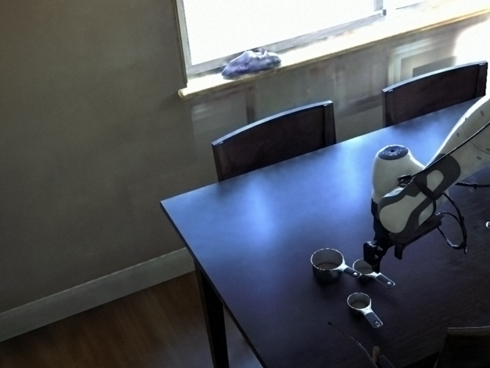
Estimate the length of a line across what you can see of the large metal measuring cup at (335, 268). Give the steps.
True span: about 8.3 cm
Edges: (334, 249), (337, 279)
Span in pixels = sqrt((337 - 334)^2 + (279 - 249)^2) = 30 px
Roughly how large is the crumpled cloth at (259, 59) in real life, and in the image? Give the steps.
True span: about 20.1 cm
Edges: (226, 67), (278, 55)
Span in pixels = sqrt((278 - 226)^2 + (67 - 55)^2) = 53 px
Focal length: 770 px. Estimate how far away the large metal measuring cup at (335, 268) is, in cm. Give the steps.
Depth = focal length * true span / span in pixels = 770 * 8.3 / 30 = 213.0 cm
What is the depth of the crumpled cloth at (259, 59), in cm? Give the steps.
Depth = focal length * true span / span in pixels = 770 * 20.1 / 53 = 292.0 cm
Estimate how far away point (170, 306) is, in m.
3.081
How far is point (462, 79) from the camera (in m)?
2.739
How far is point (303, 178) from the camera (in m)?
2.429
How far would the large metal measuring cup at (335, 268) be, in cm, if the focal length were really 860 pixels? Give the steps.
Depth = focal length * true span / span in pixels = 860 * 8.3 / 30 = 237.9 cm
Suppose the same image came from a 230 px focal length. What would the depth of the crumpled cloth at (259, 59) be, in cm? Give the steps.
Depth = focal length * true span / span in pixels = 230 * 20.1 / 53 = 87.2 cm
